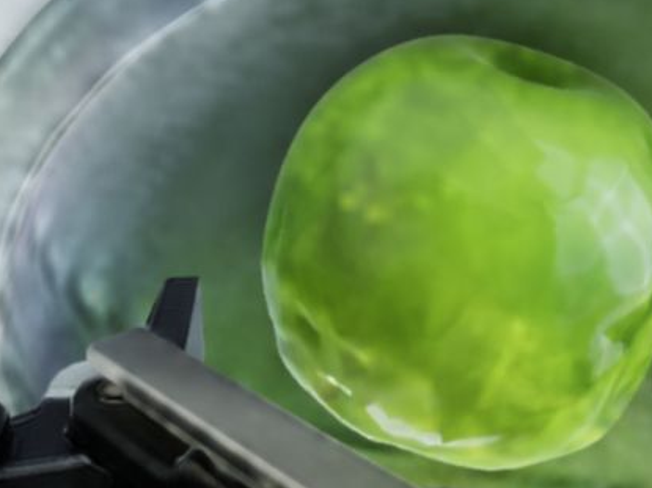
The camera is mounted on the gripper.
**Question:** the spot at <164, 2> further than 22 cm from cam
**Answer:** no

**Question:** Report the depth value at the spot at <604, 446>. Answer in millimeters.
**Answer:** about 194 mm

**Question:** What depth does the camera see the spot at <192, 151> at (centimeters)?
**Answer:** about 17.5 cm

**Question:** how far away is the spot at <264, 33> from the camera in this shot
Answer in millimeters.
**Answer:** about 159 mm

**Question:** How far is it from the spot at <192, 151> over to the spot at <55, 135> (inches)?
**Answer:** about 2.5 in

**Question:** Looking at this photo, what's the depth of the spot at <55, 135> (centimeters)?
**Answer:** about 11.2 cm

